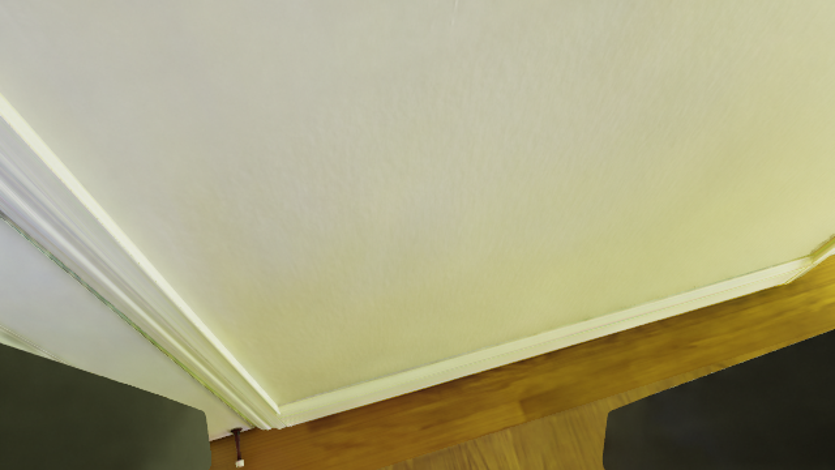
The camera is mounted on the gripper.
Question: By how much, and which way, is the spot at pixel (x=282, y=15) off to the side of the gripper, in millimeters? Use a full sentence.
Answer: The left/right displacement of the spot at pixel (x=282, y=15) relative to the tool tip is 91 millimeters left.

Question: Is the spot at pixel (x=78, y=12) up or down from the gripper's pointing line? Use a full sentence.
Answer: To aim directly at the spot at pixel (x=78, y=12), the end effector must shift, in its own frame, up.

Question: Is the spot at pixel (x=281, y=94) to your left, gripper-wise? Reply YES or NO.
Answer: YES.

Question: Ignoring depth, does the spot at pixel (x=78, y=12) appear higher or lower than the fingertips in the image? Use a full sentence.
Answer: In the image, the spot at pixel (x=78, y=12) appears higher than the fingertips.

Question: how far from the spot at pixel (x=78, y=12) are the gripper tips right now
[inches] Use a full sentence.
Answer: Distance from the claw tips to the spot at pixel (x=78, y=12) is estimated at 13.9 inches.

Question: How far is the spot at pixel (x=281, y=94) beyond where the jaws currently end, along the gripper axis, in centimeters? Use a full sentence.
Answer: In the pointing direction, the distance still to close between the jaws and the spot at pixel (x=281, y=94) is 35.4 centimeters.

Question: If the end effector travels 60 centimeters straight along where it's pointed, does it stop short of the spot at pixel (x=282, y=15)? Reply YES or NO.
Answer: NO.

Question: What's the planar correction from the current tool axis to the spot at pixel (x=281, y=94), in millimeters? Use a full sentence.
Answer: To line the gripper up with the spot at pixel (x=281, y=94) in its own frame, it should move 106 millimeters left and 49 millimeters up.

